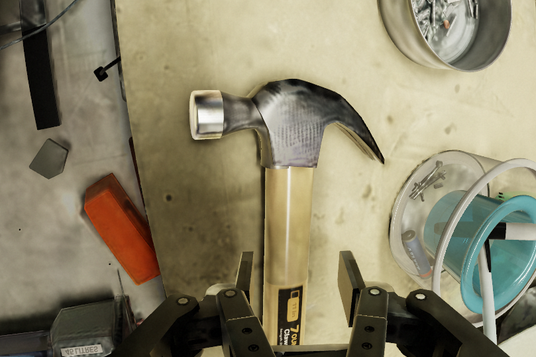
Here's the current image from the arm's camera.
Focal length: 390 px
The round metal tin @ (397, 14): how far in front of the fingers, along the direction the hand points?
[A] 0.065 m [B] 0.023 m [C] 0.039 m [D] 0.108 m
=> [C]
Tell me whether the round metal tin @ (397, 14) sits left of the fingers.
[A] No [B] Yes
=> [A]
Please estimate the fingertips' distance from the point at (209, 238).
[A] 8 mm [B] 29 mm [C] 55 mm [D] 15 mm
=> [C]
